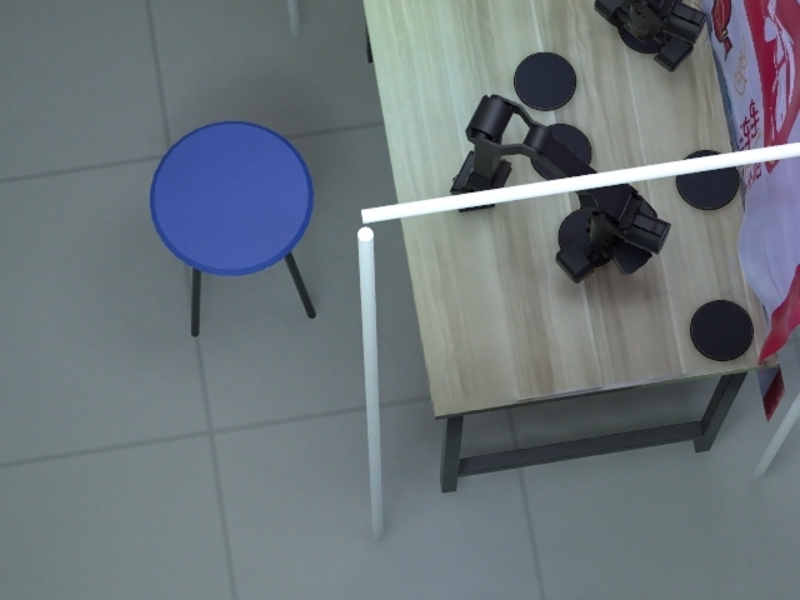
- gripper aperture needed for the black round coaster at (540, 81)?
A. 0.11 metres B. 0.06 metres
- A. 0.11 metres
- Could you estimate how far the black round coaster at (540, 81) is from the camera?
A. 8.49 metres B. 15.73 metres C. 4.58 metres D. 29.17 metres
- C. 4.58 metres
